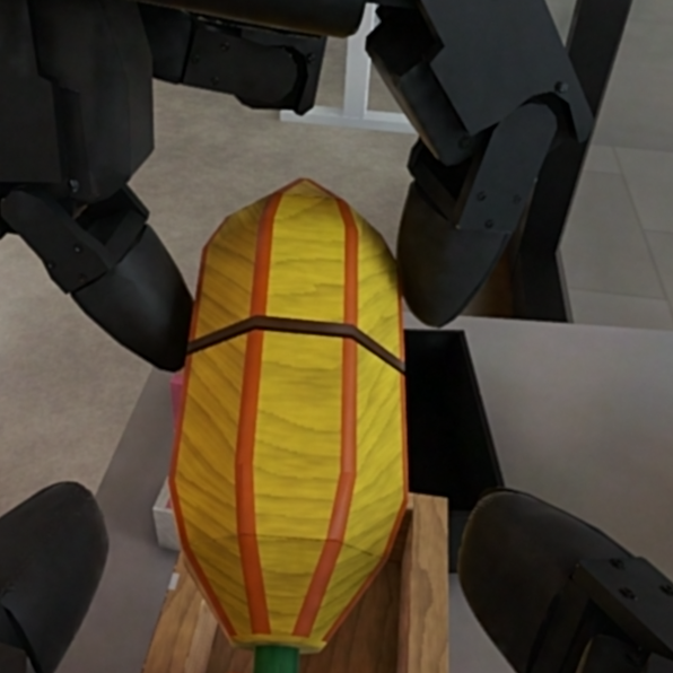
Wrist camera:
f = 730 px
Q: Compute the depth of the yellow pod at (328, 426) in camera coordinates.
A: 13.3 centimeters
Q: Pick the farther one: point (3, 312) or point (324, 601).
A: point (3, 312)
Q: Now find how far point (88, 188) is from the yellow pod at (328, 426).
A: 6.6 centimeters
